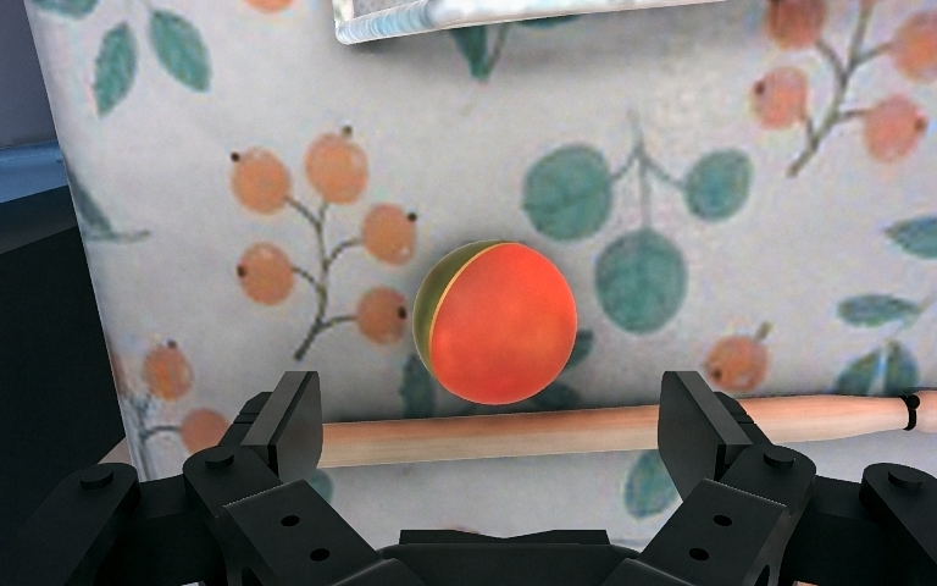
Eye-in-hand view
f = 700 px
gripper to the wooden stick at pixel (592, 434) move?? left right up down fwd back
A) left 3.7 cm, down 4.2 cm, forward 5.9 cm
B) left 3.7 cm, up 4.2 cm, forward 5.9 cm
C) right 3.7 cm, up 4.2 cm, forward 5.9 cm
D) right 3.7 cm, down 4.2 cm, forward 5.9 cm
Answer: D
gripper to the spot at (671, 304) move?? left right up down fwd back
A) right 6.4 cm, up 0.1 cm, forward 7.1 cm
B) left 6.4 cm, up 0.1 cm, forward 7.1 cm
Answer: A
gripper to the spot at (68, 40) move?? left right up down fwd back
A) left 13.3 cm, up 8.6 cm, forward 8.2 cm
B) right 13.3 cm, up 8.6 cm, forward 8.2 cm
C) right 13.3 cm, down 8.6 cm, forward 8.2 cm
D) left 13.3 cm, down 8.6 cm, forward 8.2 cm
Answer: A
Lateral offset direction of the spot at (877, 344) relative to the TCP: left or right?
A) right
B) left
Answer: A
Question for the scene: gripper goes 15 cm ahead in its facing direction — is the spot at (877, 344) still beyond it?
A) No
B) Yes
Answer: A
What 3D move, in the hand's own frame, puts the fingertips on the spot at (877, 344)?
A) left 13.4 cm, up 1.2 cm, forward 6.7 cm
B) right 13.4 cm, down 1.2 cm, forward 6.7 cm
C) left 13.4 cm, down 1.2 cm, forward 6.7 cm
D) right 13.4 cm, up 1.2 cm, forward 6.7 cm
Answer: B
